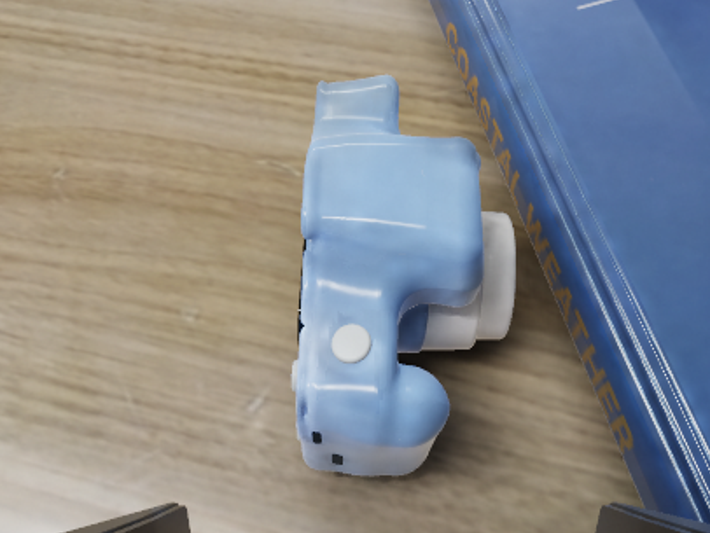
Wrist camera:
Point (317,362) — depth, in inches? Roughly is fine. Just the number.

6

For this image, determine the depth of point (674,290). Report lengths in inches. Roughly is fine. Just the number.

7

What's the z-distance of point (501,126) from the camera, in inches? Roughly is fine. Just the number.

8

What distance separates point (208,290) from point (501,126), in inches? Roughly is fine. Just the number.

3

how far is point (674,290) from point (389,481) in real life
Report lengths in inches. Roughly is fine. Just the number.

3

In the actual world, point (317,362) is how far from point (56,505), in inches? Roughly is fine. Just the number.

3

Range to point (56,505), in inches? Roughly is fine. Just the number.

7

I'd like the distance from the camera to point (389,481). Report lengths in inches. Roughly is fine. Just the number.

7

